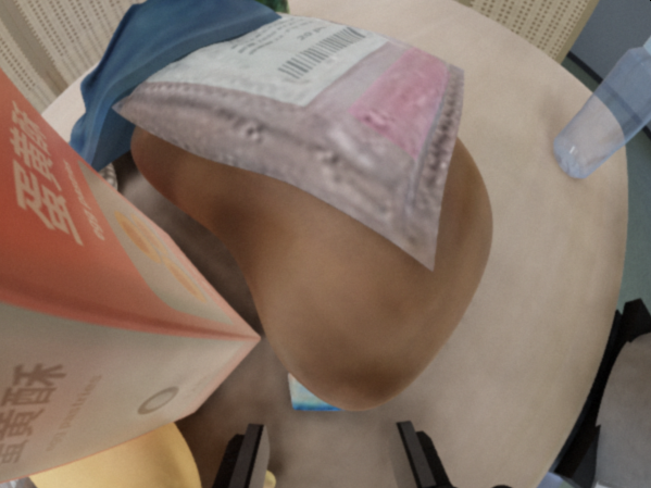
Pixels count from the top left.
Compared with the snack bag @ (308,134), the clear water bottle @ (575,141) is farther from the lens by 3.5 inches.
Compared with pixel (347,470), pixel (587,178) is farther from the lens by 3.0 inches.
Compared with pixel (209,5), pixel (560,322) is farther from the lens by 2.0 inches.
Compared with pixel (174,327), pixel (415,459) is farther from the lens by 0.8 inches.
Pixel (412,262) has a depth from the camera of 3.6 inches.
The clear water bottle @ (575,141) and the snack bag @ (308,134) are 9.9 inches apart.
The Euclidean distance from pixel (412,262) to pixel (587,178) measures 11.1 inches.
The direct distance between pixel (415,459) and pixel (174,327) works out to 3.6 inches.
